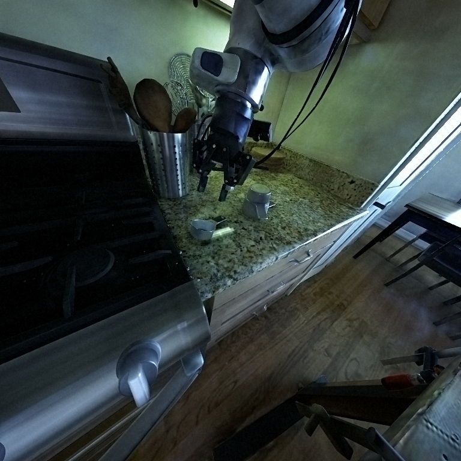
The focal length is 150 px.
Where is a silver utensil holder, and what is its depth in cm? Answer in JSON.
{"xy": [173, 156], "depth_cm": 38.9}
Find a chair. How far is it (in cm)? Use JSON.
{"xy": [448, 271], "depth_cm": 115.5}
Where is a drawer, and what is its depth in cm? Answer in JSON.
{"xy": [263, 307], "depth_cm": 97.3}
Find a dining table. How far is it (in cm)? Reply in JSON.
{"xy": [425, 208], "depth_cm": 123.8}
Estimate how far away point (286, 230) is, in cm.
43.1
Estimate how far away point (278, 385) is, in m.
0.84
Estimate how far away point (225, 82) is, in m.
0.22
